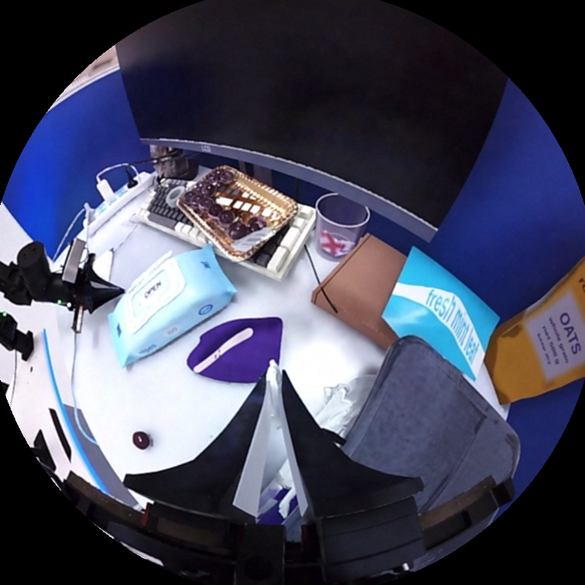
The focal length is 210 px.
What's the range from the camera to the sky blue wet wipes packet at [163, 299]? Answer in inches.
Roughly 9.4 in.
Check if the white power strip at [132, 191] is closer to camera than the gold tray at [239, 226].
No.
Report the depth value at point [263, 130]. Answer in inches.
Roughly 6.6 in.
